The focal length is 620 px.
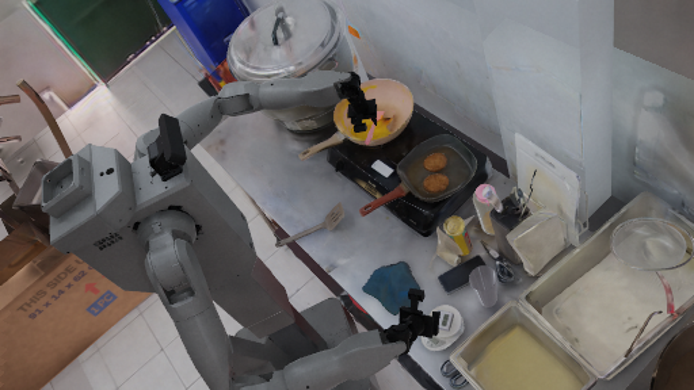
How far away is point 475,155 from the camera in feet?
7.244

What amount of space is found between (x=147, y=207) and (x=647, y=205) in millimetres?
1461

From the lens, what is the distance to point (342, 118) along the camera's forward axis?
7.931ft

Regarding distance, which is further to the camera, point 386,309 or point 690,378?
point 386,309

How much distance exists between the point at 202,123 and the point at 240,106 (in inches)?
7.47

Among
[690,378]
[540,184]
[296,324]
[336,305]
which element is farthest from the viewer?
[336,305]

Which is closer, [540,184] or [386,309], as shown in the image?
[540,184]

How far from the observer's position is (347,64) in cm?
251.0

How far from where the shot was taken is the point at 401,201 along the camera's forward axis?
2.202 metres

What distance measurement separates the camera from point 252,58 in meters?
2.409

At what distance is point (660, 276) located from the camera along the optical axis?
1711 mm

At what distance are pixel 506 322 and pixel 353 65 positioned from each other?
1242mm

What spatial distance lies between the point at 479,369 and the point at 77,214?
119.5 cm

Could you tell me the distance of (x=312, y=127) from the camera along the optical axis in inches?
103.73

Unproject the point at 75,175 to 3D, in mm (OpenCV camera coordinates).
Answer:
(-689, -50, 1577)

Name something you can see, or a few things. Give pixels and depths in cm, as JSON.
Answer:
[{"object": "wire strainer", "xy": [652, 241], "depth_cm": 182.9}, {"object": "white kitchen scale", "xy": [456, 327], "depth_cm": 195.1}, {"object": "dark frying pan", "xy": [414, 160], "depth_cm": 223.3}, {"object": "beige wok", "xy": [392, 94], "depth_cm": 241.0}]

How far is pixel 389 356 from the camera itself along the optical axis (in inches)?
64.65

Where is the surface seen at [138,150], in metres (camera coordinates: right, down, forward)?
(-0.622, -0.132, 1.860)
